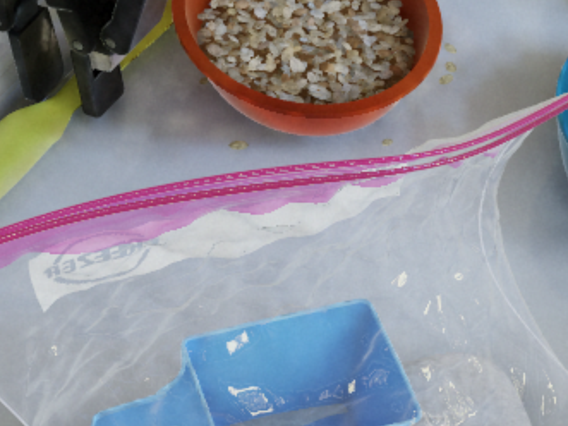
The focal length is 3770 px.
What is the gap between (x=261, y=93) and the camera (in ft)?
5.018

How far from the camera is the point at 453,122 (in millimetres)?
1578

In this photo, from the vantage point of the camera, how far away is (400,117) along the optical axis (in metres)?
1.579

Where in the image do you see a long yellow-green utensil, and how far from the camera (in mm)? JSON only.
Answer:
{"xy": [30, 133], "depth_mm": 1565}

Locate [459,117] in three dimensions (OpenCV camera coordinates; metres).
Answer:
(0.073, -0.040, 1.581)

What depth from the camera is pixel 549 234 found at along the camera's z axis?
153.8 cm

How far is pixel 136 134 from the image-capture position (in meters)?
1.570

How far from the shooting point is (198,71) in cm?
159.6

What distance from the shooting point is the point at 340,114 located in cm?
152.5

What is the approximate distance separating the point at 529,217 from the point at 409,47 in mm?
91

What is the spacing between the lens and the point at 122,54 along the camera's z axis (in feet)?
5.021

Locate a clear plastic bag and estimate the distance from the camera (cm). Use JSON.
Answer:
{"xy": [229, 298], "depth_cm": 131.7}

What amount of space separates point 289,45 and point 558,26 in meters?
0.128

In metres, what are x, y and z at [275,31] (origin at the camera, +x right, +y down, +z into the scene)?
(-0.004, -0.076, 1.577)

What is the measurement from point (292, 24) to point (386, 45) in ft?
0.133
